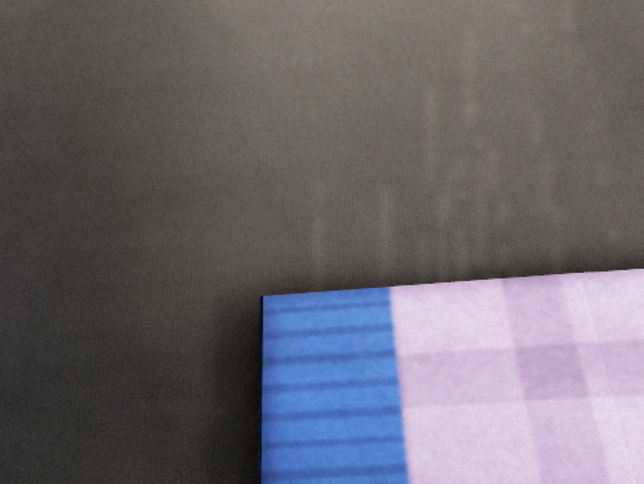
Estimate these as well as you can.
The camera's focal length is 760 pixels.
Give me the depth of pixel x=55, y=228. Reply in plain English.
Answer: Estimated at 224 millimeters.
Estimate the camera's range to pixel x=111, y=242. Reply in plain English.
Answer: Roughly 219 millimeters.
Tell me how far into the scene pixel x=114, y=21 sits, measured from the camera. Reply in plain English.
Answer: I'd estimate 279 millimeters.
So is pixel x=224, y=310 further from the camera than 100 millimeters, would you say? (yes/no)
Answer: yes
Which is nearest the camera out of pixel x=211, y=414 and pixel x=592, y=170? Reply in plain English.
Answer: Pixel x=211, y=414, it seems.
